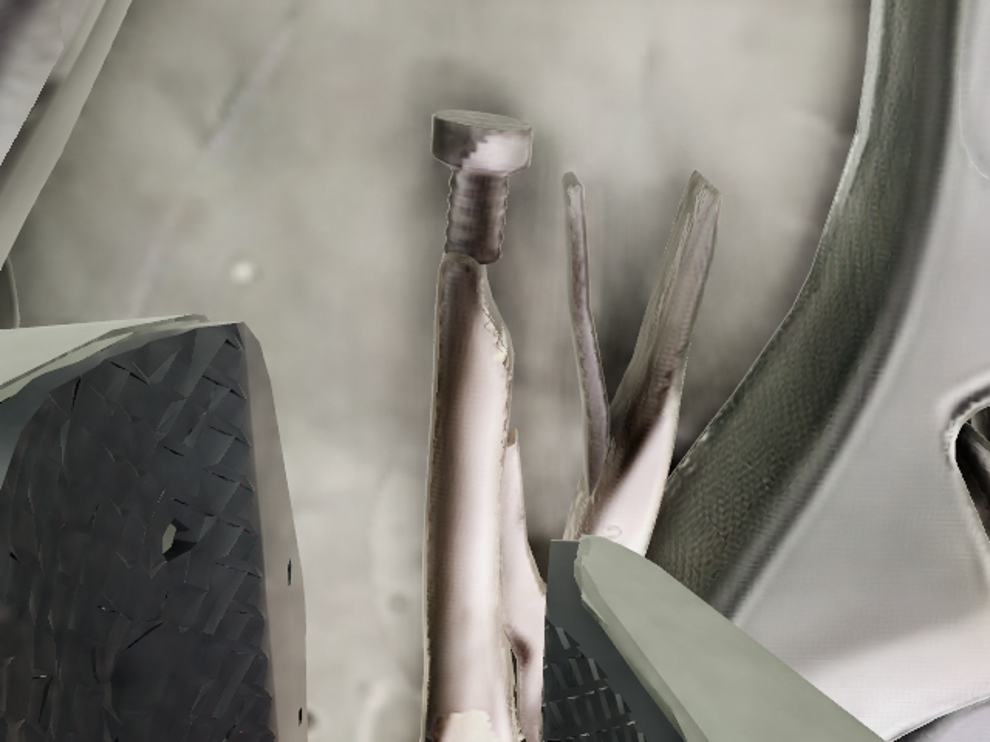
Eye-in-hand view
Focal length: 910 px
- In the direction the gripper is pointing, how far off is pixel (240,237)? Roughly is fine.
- Roughly 2 in.
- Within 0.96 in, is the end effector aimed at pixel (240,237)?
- Nope.
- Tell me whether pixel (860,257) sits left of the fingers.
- Nope.
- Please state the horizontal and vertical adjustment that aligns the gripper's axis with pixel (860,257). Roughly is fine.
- 2 in right, then 1 in up.
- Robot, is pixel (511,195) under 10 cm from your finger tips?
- Yep.
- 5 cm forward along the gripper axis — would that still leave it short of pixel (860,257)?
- Nope.
